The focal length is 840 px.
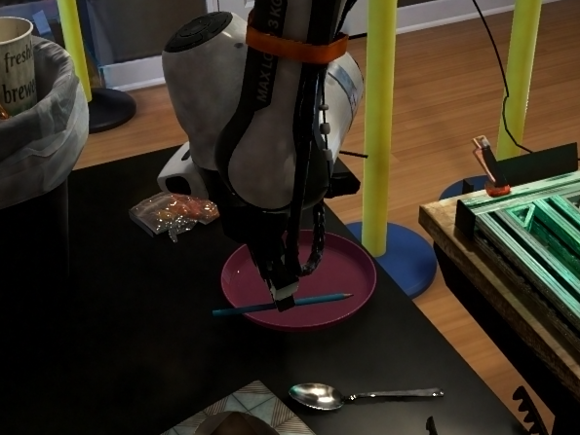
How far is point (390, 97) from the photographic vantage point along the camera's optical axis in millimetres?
1946

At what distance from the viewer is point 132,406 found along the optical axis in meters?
0.878

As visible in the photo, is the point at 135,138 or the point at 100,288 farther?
the point at 135,138

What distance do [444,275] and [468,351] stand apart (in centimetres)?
90.9

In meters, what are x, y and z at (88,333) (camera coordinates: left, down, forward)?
(0.234, 0.134, 0.973)

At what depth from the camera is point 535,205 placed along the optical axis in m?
1.002

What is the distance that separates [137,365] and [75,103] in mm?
296

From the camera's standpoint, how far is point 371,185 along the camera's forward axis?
2073mm

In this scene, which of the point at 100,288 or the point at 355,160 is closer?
the point at 100,288

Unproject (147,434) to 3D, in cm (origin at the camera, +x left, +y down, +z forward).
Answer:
(14.3, 21.9, 84.6)

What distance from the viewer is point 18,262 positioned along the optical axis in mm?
939

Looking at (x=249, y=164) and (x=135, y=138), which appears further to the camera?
(x=135, y=138)

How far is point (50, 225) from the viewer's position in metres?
0.954

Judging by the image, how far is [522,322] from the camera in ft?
2.943

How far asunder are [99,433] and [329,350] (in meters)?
0.262

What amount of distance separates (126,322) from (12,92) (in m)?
0.294

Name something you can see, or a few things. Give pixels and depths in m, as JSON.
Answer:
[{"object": "metal spoon", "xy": [332, 396], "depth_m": 0.877}, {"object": "bin liner", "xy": [61, 132], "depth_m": 0.890}, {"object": "thin blue rod", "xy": [260, 308], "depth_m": 0.957}]

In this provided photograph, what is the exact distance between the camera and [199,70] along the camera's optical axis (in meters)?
0.734
